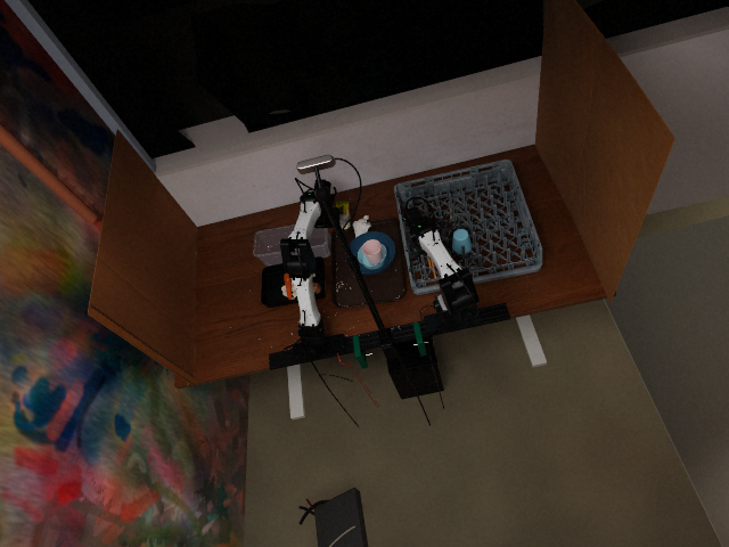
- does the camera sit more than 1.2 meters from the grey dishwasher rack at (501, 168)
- Yes.
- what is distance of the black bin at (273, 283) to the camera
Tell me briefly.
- About 2.16 meters from the camera.
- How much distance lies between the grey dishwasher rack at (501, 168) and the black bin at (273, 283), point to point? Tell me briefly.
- Roughly 1.06 meters in a straight line.
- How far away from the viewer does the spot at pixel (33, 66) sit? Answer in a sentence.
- Its depth is about 1.59 meters.
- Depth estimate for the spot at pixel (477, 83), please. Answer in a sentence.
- It's roughly 2.01 meters from the lens.
